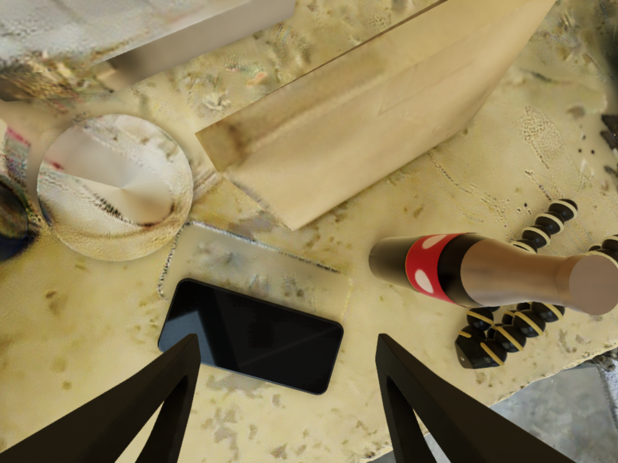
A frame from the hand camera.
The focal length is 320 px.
For this image, is the cardboard box at x=324, y=139 less than 87mm away from the camera? (yes/no)
No.
closest to cam between the black phone at x=309, y=363 and point x=396, y=98?
Point x=396, y=98.
Distance of the black flexible tripod at x=494, y=343 from the lens?
323mm.
Relative to the camera, is point x=583, y=308 farther off than point x=143, y=6? (yes/no)
No.
Where along the depth axis is the round dish at x=112, y=205, counting from the camera?
308mm.
Please compare point x=517, y=337 and point x=369, y=130 and say which is nearer to the camera.
Point x=369, y=130.
Given 200mm, is point x=97, y=158 nearer the camera than that? (yes/no)
No.
